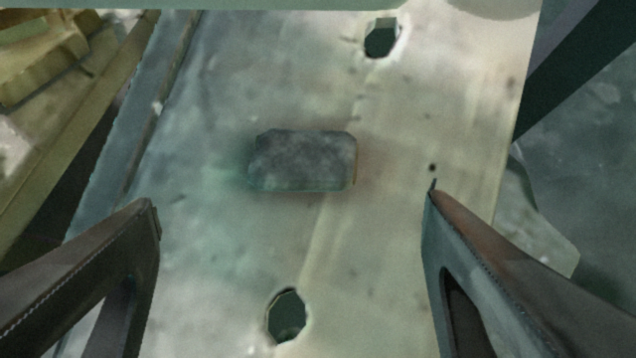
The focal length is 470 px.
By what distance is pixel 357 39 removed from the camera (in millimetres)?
192

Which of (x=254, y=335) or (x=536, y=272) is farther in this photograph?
(x=254, y=335)

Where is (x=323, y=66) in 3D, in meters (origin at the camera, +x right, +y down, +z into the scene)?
(0.002, -0.045, 0.189)

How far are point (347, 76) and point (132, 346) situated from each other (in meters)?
0.128

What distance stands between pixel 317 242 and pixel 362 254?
0.017 meters

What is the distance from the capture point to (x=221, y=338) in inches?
6.43

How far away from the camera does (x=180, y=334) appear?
0.164 meters

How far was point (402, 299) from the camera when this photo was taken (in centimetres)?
16.6

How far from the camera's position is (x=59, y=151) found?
1.056 ft

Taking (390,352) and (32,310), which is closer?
(32,310)

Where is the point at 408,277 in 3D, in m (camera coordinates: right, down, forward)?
(0.032, 0.035, 0.168)

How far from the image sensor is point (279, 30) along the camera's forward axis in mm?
193

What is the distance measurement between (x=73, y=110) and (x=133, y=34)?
71mm

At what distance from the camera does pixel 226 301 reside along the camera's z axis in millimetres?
166

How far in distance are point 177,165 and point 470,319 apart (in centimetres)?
12.2

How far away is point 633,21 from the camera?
1.276ft

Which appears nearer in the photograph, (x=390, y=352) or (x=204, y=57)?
(x=390, y=352)
